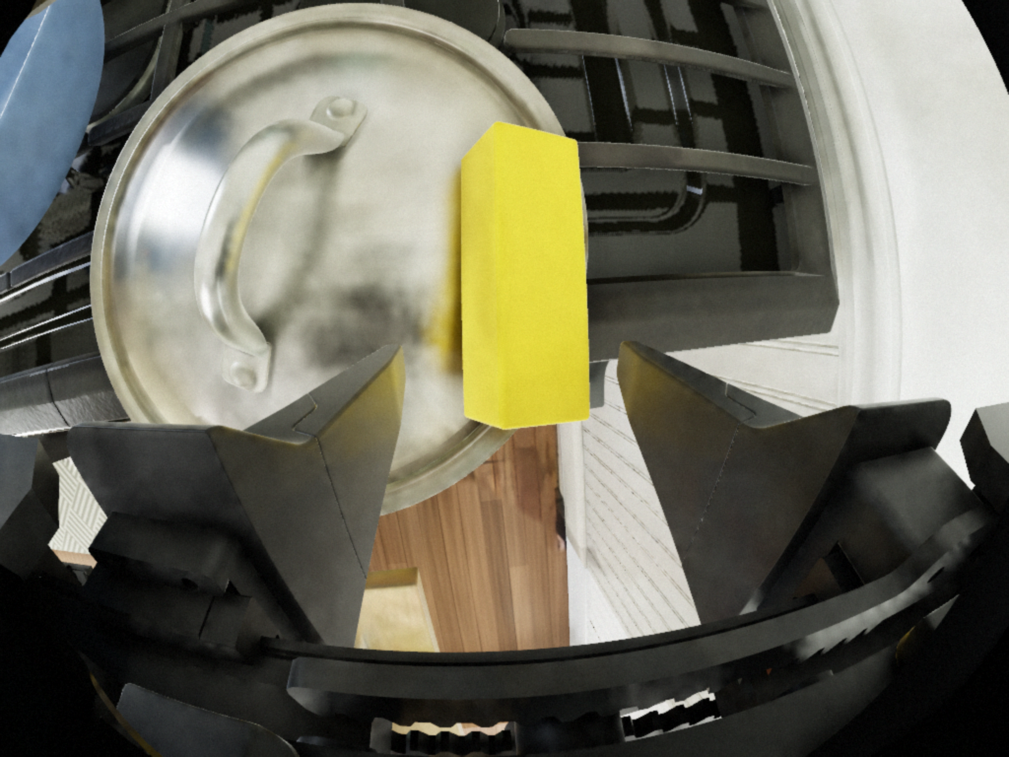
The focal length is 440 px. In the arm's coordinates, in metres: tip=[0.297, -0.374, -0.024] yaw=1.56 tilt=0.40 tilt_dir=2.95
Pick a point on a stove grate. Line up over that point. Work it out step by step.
Stove grate: pixel (628, 316)
Where the gripper would land: (502, 354)
Error right in the picture ≈ 0.048 m
Error up in the picture ≈ 0.013 m
Picture right, in the arm's axes = (cos(yaw), sin(yaw)) = (cos(1.56), sin(1.56)) = (0.011, 1.000)
Picture up, in the arm's axes = (-sin(yaw), cos(yaw)) = (-1.000, 0.011)
Move = error right × picture right + error up × picture up = 0.048 × (0.011, 1.000) + 0.013 × (-1.000, 0.011) = (-0.012, 0.048) m
Goal = tip + move = (0.297, -0.374) + (-0.012, 0.048) = (0.285, -0.326) m
Distance to move = √((-0.012)² + 0.048²) = 0.049 m
Lined up before the move (within 0.02 m)? 0.049 ≥ 0.02, so no
